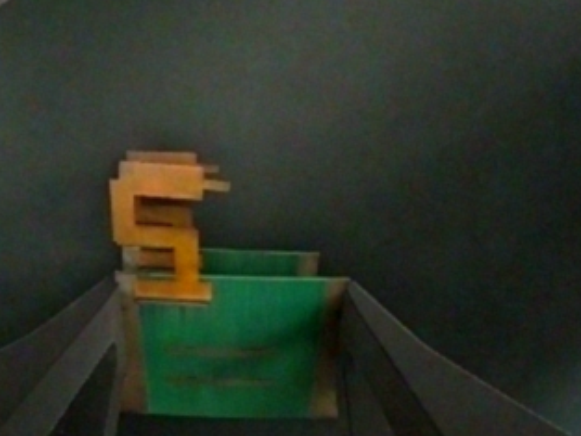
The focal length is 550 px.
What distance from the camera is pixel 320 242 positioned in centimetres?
13.1

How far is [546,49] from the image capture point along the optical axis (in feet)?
0.38

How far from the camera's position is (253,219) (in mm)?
127

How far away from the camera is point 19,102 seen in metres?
0.11

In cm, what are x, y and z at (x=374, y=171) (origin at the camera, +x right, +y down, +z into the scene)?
(1.9, -1.0, 12.4)

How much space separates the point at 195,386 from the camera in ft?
0.38

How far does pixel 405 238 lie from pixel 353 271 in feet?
0.05

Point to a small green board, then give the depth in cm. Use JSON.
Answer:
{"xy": [175, 323], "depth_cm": 10.9}

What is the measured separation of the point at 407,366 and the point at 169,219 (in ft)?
0.22

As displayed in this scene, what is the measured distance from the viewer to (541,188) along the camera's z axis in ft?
0.42

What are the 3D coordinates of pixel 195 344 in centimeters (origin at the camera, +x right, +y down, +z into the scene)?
(-1.9, 2.6, 11.1)

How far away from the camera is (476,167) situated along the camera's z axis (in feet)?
0.41

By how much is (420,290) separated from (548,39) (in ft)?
0.23

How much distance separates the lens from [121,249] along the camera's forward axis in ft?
0.42

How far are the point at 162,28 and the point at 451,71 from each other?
0.210 ft
